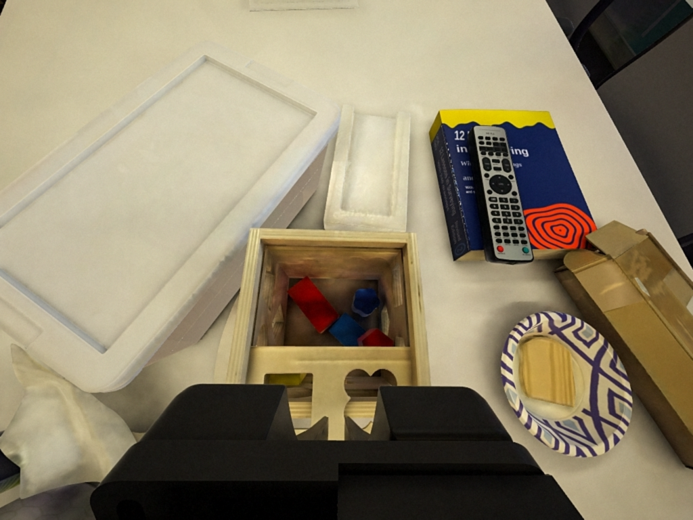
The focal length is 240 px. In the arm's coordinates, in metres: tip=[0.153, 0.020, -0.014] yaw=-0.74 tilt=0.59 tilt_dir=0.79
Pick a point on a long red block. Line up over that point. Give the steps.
Long red block: at (313, 302)
Where the gripper would land: (335, 407)
Offset right in the image ≈ -0.027 m
Offset up in the image ≈ 0.085 m
Image right, in the arm's axes = (cos(yaw), sin(yaw)) = (cos(-0.74), sin(-0.74)) = (0.738, -0.674)
Image up, in the arm's axes = (-sin(yaw), cos(yaw)) = (0.674, 0.738)
Move = offset right × image right + offset up × image up = -0.027 × (0.738, -0.674) + 0.085 × (0.674, 0.738) = (0.037, 0.081) m
Target = tip + move = (0.153, 0.020) + (0.037, 0.081) = (0.190, 0.101) m
Length of the move = √(0.037² + 0.081²) = 0.089 m
Lined up already (within 0.02 m)? 0.089 ≥ 0.02, so no
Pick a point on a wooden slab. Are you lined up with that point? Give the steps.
Wooden slab: at (547, 370)
Where the gripper would land: (335, 407)
Offset right in the image ≈ 0.264 m
Offset up in the image ≈ 0.010 m
Image right, in the arm's axes = (cos(yaw), sin(yaw)) = (cos(-0.74), sin(-0.74)) = (0.738, -0.674)
Image up, in the arm's axes = (-sin(yaw), cos(yaw)) = (0.674, 0.738)
Move = offset right × image right + offset up × image up = 0.264 × (0.738, -0.674) + 0.010 × (0.674, 0.738) = (0.202, -0.171) m
Target = tip + move = (0.153, 0.020) + (0.202, -0.171) = (0.355, -0.151) m
Length of the move = √(0.202² + (-0.171)²) = 0.265 m
Lined up (within 0.02 m)? 0.265 ≥ 0.02, so no
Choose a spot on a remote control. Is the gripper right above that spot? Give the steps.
Remote control: at (498, 189)
Where the gripper would land: (335, 407)
Offset right in the image ≈ 0.203 m
Offset up in the image ≈ 0.230 m
Image right, in the arm's axes = (cos(yaw), sin(yaw)) = (cos(-0.74), sin(-0.74)) = (0.738, -0.674)
Image up, in the arm's axes = (-sin(yaw), cos(yaw)) = (0.674, 0.738)
Move = offset right × image right + offset up × image up = 0.203 × (0.738, -0.674) + 0.230 × (0.674, 0.738) = (0.305, 0.033) m
Target = tip + move = (0.153, 0.020) + (0.305, 0.033) = (0.458, 0.053) m
Length of the move = √(0.305² + 0.033²) = 0.307 m
Lined up (within 0.02 m)? 0.307 ≥ 0.02, so no
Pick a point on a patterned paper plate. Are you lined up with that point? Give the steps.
Patterned paper plate: at (595, 385)
Where the gripper would land: (335, 407)
Offset right in the image ≈ 0.320 m
Offset up in the image ≈ -0.006 m (measured in the arm's xy plane; from this camera angle, the point appears above the landing spot)
Image right, in the arm's axes = (cos(yaw), sin(yaw)) = (cos(-0.74), sin(-0.74)) = (0.738, -0.674)
Image up, in the arm's axes = (-sin(yaw), cos(yaw)) = (0.674, 0.738)
Move = offset right × image right + offset up × image up = 0.320 × (0.738, -0.674) + (-0.006) × (0.674, 0.738) = (0.232, -0.220) m
Target = tip + move = (0.153, 0.020) + (0.232, -0.220) = (0.385, -0.200) m
Length of the move = √(0.232² + (-0.220)²) = 0.320 m
Lined up (within 0.02 m)? 0.320 ≥ 0.02, so no
